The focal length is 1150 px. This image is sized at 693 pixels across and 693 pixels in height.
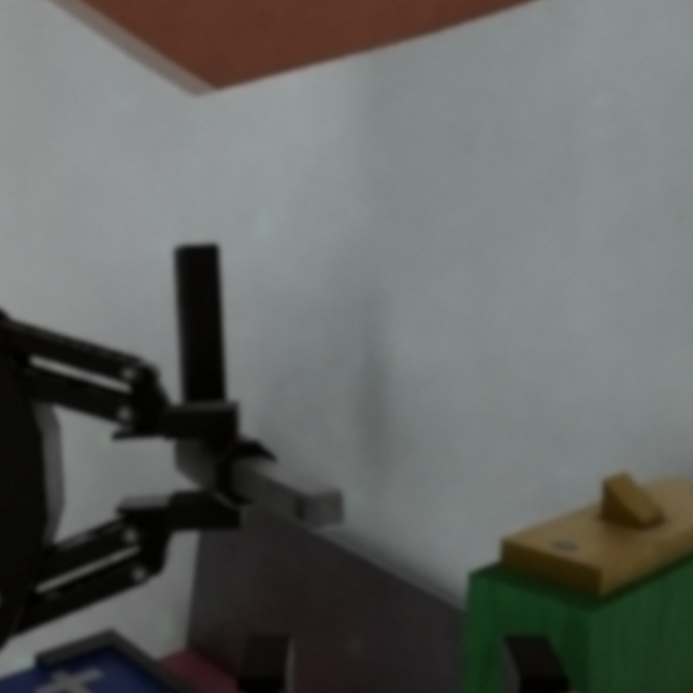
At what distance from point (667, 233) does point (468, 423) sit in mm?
99

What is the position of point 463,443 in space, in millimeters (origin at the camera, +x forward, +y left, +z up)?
(405, -41, -34)

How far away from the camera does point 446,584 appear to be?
41.6 centimetres

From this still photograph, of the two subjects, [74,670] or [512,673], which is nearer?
[512,673]

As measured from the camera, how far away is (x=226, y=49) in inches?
61.64

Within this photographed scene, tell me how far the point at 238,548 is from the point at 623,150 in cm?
23.0

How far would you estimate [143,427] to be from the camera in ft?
1.000

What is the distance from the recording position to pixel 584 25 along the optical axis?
357mm

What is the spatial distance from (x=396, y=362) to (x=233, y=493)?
14.0 cm

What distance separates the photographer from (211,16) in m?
1.579

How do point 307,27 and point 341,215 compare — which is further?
point 307,27

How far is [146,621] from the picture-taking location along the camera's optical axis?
54.2 centimetres

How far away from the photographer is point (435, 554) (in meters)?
0.419

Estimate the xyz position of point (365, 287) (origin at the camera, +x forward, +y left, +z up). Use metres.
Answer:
(0.429, -0.007, 0.022)

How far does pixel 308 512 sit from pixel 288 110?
0.239m

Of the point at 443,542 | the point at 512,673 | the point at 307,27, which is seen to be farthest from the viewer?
the point at 307,27

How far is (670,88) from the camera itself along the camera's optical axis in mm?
339
